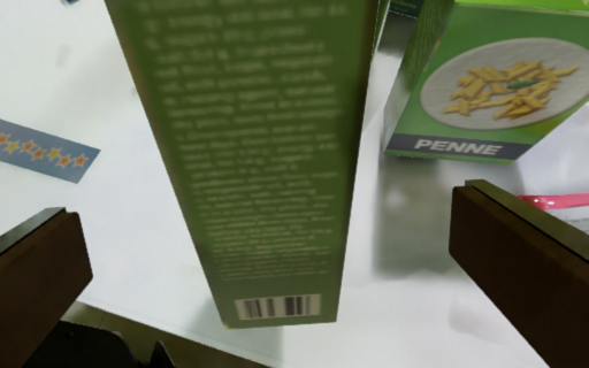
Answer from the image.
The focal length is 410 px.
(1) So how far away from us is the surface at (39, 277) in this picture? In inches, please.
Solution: About 2.6 inches.
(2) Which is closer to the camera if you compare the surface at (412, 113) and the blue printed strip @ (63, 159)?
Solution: Should be the surface at (412, 113).
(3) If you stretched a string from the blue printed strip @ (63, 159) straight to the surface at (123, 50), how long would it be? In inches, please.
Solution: ~11.2 inches
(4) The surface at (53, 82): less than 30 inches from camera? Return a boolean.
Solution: True
